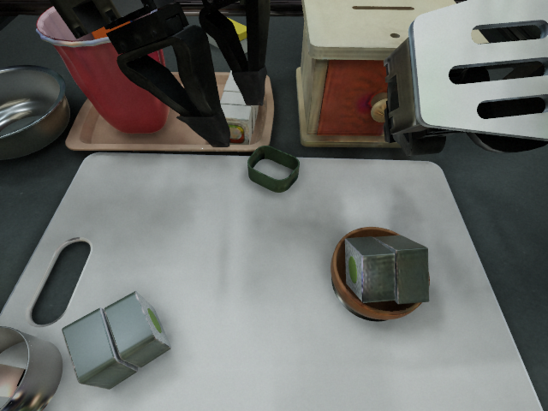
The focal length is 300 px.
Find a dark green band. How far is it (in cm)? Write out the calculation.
Location: (286, 161)
Edge pixels: (248, 158), (297, 179)
Span in pixels = sqrt((297 - 248)^2 + (179 - 158)^2) = 53 px
Actual span ≈ 5.1 cm
Distance = focal length * actual span / span in pixels = 300 * 5.1 / 53 = 28.9 cm
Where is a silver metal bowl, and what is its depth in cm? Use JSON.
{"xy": [29, 87], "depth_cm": 35.3}
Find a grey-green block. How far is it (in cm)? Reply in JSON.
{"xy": [361, 268], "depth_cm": 18.6}
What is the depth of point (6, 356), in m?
0.20
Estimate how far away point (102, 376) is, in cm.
17.1
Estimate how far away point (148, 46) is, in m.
0.15
